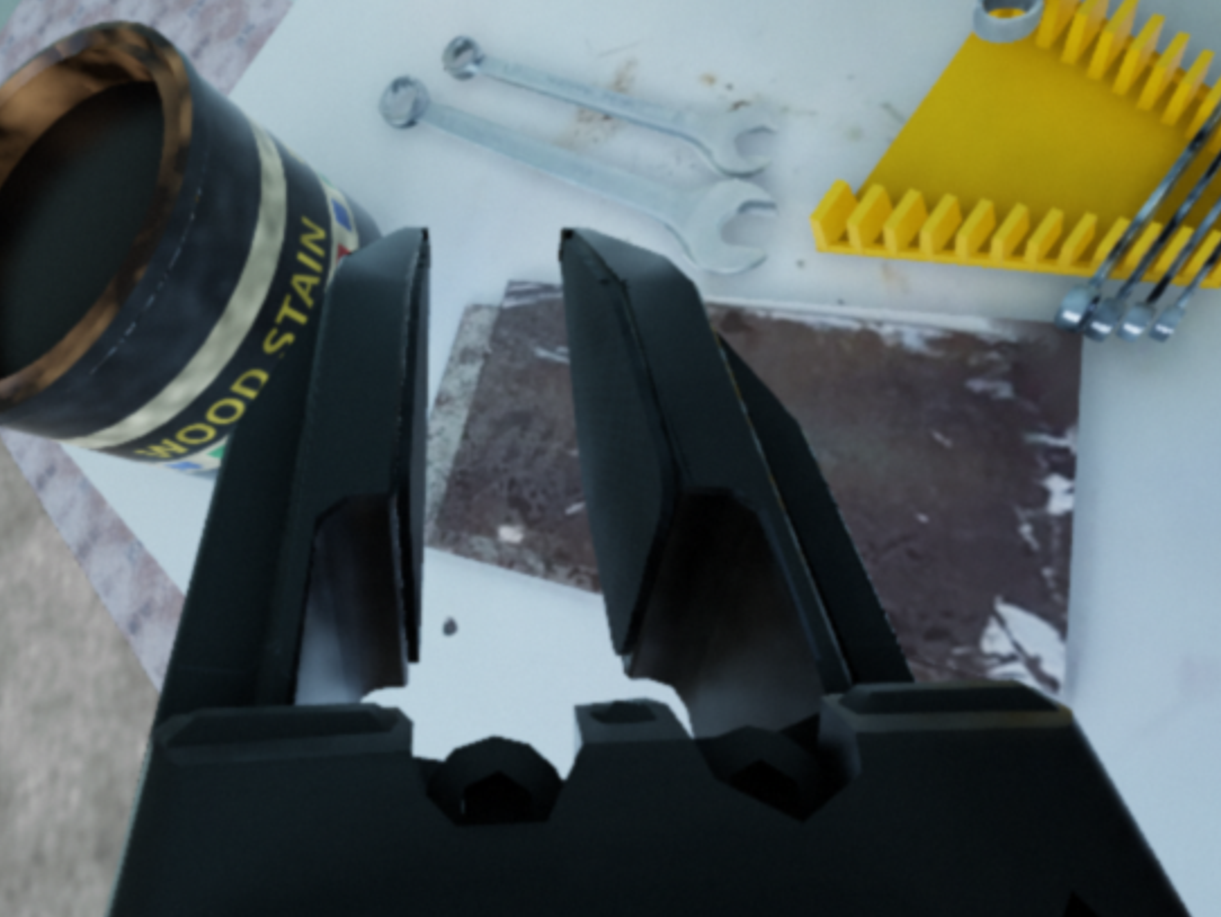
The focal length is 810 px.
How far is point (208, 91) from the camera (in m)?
0.283
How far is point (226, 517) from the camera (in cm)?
6.3
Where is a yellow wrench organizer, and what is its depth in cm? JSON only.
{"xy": [1005, 116], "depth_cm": 26.1}
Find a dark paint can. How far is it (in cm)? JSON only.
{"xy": [140, 242], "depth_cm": 25.1}
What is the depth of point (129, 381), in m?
0.265
